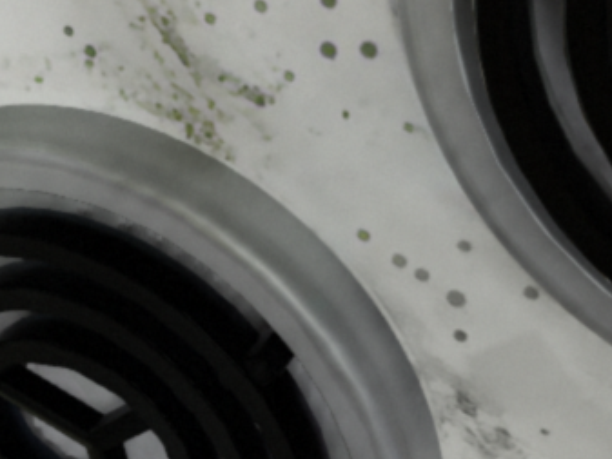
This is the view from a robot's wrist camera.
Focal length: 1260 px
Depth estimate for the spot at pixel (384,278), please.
About 21.3 cm.
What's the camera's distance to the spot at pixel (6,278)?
About 23.1 cm.
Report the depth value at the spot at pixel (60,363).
About 23.2 cm.
